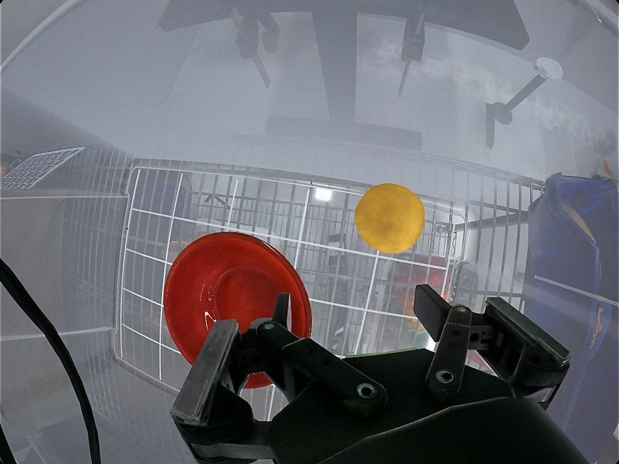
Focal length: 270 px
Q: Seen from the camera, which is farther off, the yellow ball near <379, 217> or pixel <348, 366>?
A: yellow ball near <379, 217>
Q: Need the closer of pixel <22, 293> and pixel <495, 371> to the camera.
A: pixel <22, 293>
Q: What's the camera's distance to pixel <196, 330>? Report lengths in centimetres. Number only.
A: 26.9
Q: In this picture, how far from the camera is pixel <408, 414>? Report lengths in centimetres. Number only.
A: 6.0
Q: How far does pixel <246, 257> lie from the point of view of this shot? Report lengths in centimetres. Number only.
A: 27.6
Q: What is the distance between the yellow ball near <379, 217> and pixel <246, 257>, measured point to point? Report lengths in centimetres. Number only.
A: 14.4
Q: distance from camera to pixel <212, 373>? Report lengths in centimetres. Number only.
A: 7.3
